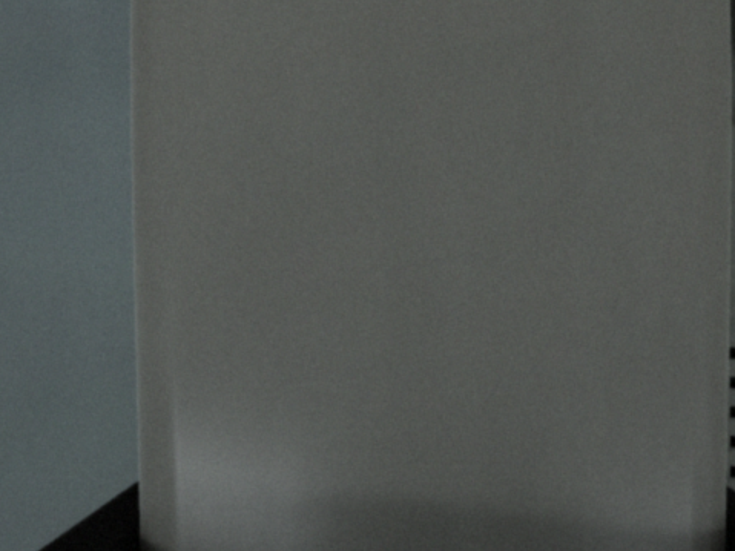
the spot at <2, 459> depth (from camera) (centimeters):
18
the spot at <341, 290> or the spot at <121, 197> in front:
spot at <341, 290>
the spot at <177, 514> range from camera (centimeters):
8
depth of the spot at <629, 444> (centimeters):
7
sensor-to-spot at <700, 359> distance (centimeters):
8
